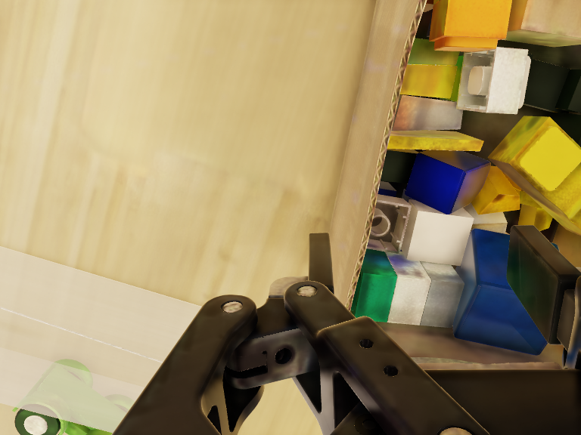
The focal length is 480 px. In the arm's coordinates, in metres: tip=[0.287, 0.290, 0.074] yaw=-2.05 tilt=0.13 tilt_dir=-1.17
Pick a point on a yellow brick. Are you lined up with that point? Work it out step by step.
Yellow brick: at (441, 82)
Going straight down, the gripper lands at: (353, 165)
Error right in the image: about 0.048 m
Error up in the image: about 0.052 m
Image right, in the arm's axes = (cos(yaw), sin(yaw)) = (cos(-2.05), sin(-2.05)) = (-0.461, -0.887)
Image up, in the arm's axes = (-sin(yaw), cos(yaw)) = (0.887, -0.461)
Move = error right * image right + error up * image up = 0.048 * (-0.461, -0.887) + 0.052 * (0.887, -0.461) = (0.024, -0.067) m
Goal = tip + move = (0.287, 0.290) + (0.024, -0.067) = (0.311, 0.223) m
Length of the move = sqrt(0.024^2 + (-0.067)^2) = 0.071 m
Lined up (within 0.02 m)? 0.071 >= 0.02, so no
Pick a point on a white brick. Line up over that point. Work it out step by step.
White brick: at (489, 81)
Going straight down, the gripper lands at: (353, 165)
Error right in the image: about 0.063 m
Error up in the image: about 0.052 m
Image right, in the arm's axes = (cos(yaw), sin(yaw)) = (cos(-2.05), sin(-2.05)) = (-0.461, -0.887)
Image up, in the arm's axes = (-sin(yaw), cos(yaw)) = (0.887, -0.461)
Move = error right * image right + error up * image up = 0.063 * (-0.461, -0.887) + 0.052 * (0.887, -0.461) = (0.017, -0.080) m
Goal = tip + move = (0.287, 0.290) + (0.017, -0.080) = (0.304, 0.210) m
Length of the move = sqrt(0.017^2 + (-0.080)^2) = 0.082 m
Lined up before moving (within 0.02 m)? 0.082 >= 0.02, so no
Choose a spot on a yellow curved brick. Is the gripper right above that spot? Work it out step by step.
Yellow curved brick: at (554, 169)
Going straight down, the gripper lands at: (353, 165)
Error right in the image: about 0.099 m
Error up in the image: about 0.004 m
Image right, in the arm's axes = (cos(yaw), sin(yaw)) = (cos(-2.05), sin(-2.05)) = (-0.461, -0.887)
Image up, in the arm's axes = (-sin(yaw), cos(yaw)) = (0.887, -0.461)
Move = error right * image right + error up * image up = 0.099 * (-0.461, -0.887) + 0.004 * (0.887, -0.461) = (-0.042, -0.090) m
Goal = tip + move = (0.287, 0.290) + (-0.042, -0.090) = (0.245, 0.200) m
Length of the move = sqrt((-0.042)^2 + (-0.090)^2) = 0.099 m
Lined up (within 0.02 m)? 0.099 >= 0.02, so no
